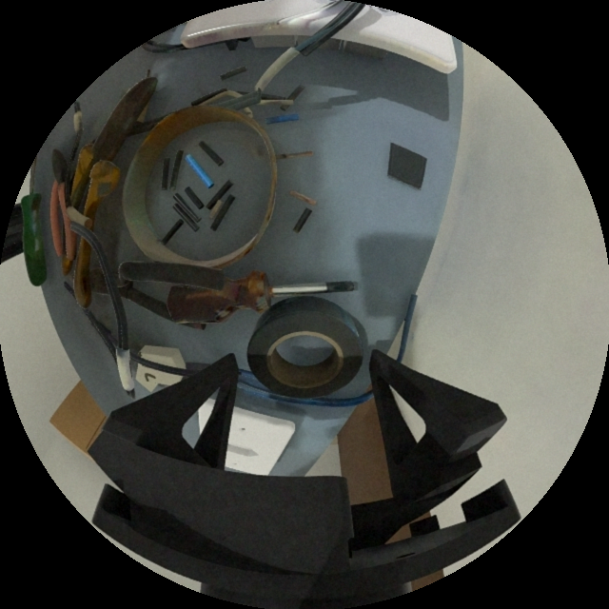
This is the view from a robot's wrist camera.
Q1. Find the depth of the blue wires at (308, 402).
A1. about 0.149 metres

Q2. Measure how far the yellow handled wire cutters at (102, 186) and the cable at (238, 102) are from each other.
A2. about 0.084 metres

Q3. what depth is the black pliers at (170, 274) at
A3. about 0.082 metres

